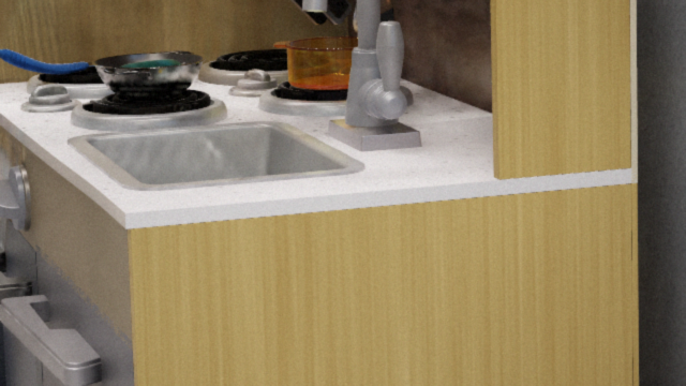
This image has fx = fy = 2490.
The camera sees the blue handled utensil located at column 10, row 58 at a depth of 7 feet.
The range offset of the spot at pixel column 199, row 26 beyond the spot at pixel column 360, row 294 is 2 feet.
The camera sees the dark grey metal container located at column 154, row 87 at a depth of 7 feet.
The camera's distance to the spot at pixel column 666, row 338 comes out to 7 feet.
The distance between the lens and the tap lever located at column 392, row 76 is 6 feet.
The z-distance from the camera to the stove knob located at column 59, row 93 is 7 feet.
From the lens, the control knob located at column 15, row 192 is about 7 feet away.
